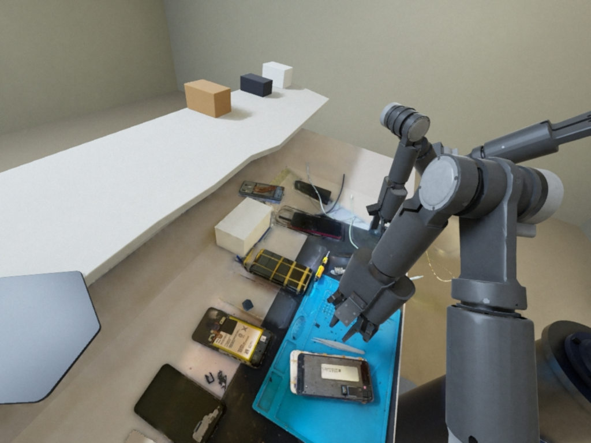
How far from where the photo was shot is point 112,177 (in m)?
0.470

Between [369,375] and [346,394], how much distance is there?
63 millimetres

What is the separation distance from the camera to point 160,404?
403 mm

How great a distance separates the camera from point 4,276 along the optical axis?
30.3 centimetres

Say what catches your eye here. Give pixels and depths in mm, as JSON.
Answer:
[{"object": "red edged phone", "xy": [323, 226], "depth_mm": 770}, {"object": "black phone case", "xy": [185, 417], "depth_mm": 395}, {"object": "open phone", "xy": [318, 379], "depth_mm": 449}]

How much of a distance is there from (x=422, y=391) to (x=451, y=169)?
31.98 inches

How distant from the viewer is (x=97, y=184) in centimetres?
44.9

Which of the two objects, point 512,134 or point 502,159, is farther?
point 512,134

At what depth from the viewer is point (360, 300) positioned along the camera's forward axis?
34.2 cm

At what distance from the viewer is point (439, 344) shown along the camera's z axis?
135.4 centimetres

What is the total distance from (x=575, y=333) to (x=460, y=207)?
480 millimetres

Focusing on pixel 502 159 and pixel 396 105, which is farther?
pixel 396 105

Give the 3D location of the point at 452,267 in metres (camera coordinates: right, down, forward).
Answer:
(1.211, 0.354, 1.815)

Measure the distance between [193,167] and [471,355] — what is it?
22.17 inches

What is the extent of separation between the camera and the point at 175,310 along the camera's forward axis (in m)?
0.522

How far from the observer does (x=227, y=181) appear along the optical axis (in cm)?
88.9

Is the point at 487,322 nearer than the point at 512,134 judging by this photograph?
Yes

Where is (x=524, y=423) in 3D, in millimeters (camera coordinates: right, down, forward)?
(165, 145, 169)
